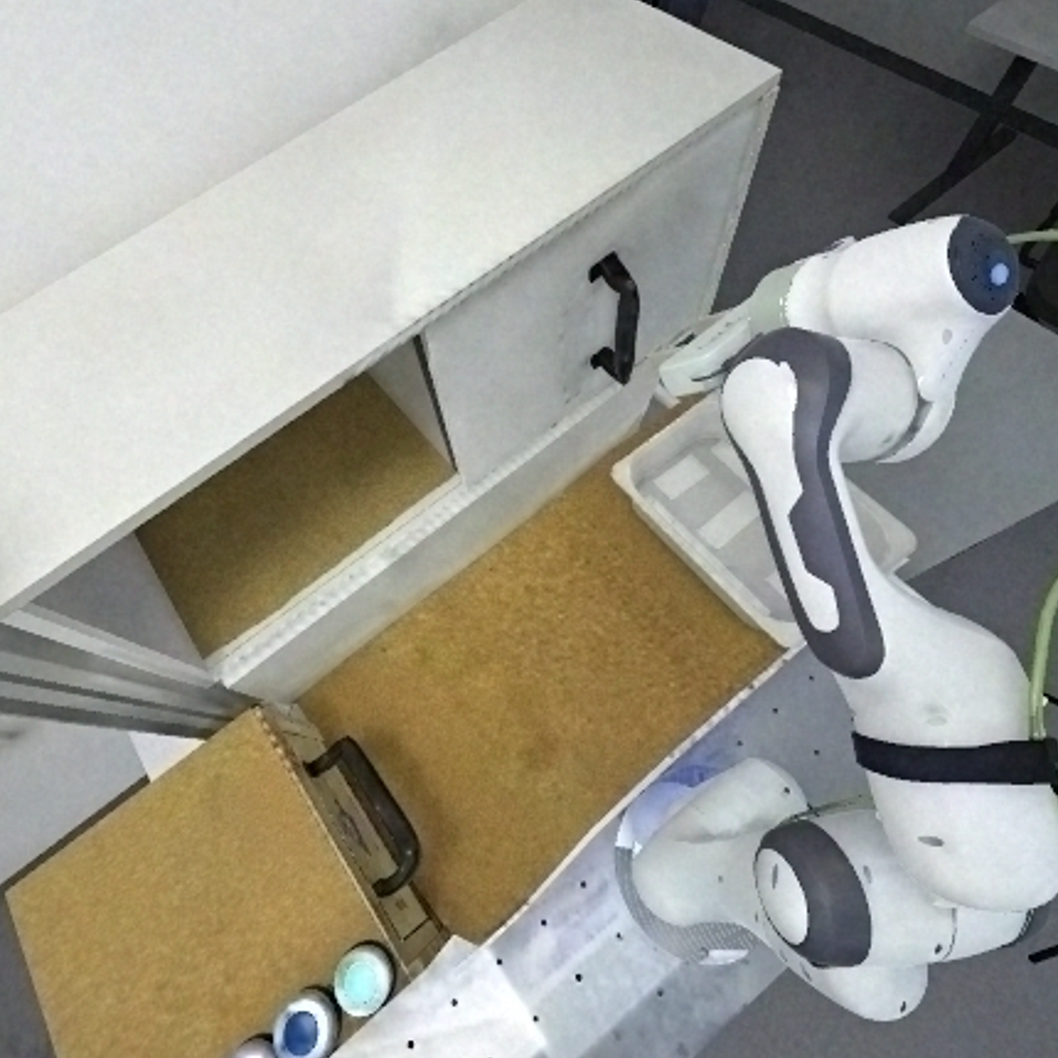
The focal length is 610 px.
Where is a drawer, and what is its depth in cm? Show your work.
Position in the image: (380, 872)
Edges: (329, 747), (425, 917)
Span in the image = √((425 - 329)² + (917 - 747)²) = 195 px
Physical span ≈ 29.7 cm
Distance from the camera = focal length · physical span / span in the image = 610 · 29.7 / 195 = 92.9 cm
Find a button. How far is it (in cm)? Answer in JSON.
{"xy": [306, 997], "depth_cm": 70.3}
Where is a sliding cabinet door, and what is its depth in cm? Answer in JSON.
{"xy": [503, 357], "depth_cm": 76.2}
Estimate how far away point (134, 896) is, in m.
0.806
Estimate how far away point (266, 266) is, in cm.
67.0
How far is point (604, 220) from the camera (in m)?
0.691
